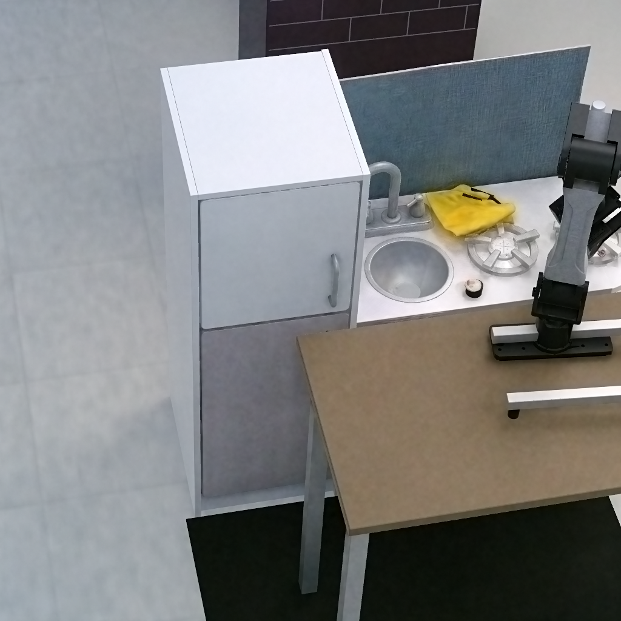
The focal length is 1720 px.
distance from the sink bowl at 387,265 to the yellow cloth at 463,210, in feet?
0.6
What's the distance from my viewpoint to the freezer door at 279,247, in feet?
9.2
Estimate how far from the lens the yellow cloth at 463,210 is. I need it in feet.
10.4
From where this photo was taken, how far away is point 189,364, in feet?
10.0
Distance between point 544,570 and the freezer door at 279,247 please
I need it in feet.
3.0
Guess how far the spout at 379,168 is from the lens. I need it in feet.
10.0
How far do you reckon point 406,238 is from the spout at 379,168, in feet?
0.6
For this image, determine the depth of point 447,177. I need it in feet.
10.6
